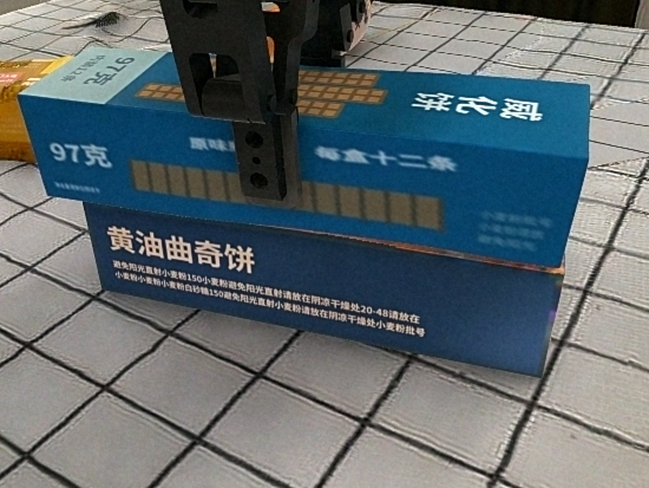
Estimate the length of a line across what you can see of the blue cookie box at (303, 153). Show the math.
Real span ≈ 20.2 cm
Opposite edges: (27, 130), (585, 177)
Span in pixels = √((585 − 27)² + (177 − 130)²) = 560 px
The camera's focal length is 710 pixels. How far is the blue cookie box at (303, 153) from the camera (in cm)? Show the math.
Distance from the camera = focal length × real span / span in pixels = 710 × 20.2 / 560 = 25.6 cm
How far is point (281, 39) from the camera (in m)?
0.217
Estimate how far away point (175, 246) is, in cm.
30.4
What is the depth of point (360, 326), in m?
0.288
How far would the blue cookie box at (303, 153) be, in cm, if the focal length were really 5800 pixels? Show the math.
Distance from the camera = focal length × real span / span in pixels = 5800 × 20.2 / 560 = 209.2 cm
